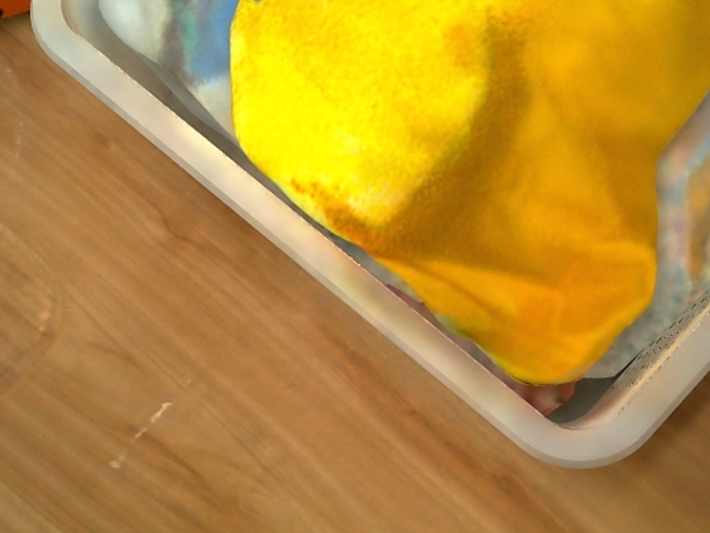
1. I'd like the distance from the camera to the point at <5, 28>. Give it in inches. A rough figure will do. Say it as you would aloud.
Forty-five inches
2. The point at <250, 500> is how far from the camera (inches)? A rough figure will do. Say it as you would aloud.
Forty-one inches
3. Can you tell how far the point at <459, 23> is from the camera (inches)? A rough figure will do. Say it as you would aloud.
Thirty-seven inches
